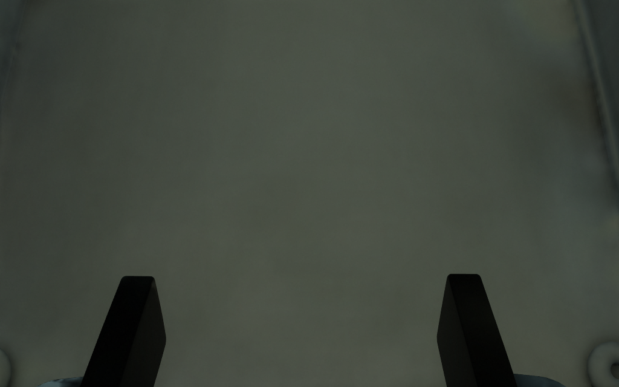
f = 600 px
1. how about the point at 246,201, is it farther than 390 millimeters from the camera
No
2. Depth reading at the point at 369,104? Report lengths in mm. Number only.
262
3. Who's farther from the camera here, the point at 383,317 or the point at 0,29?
point at 0,29
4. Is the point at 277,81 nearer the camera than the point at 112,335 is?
No
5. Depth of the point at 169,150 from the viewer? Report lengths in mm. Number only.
252
